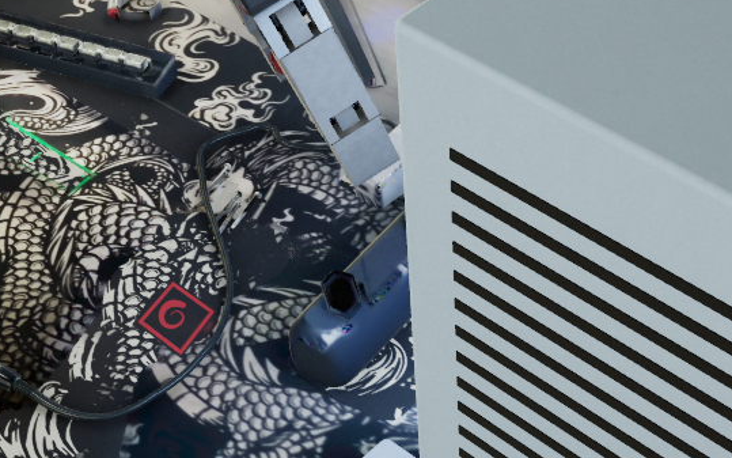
<question>How far back from the black power strip located at [330, 349] is the long black tray located at [103, 67] along the optical axis?</question>
<answer>0.261 m</answer>
<question>I want to know how far the soldering iron cord located at [162, 390] is from the camera.</question>
<answer>0.978 m</answer>
<question>Does the camera see the spot at [712, 184] at a greater distance than the spot at [86, 262]?</question>
<answer>No</answer>
<question>What is the distance between the camera and the spot at [553, 321]?</question>
<answer>0.546 m</answer>
<question>Depth check: is the spot at [583, 296] in front of the spot at [188, 112] from the camera's point of view?</question>
<answer>Yes</answer>
